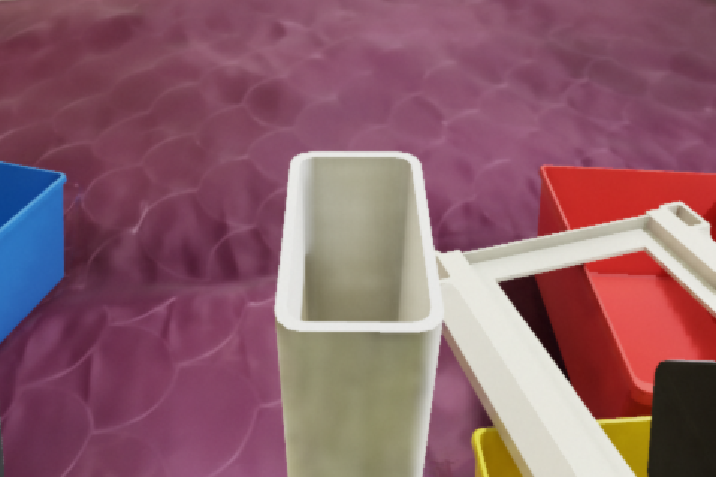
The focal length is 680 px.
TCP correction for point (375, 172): 1cm to the right; 2cm up
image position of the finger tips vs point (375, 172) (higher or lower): lower
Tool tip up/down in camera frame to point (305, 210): up
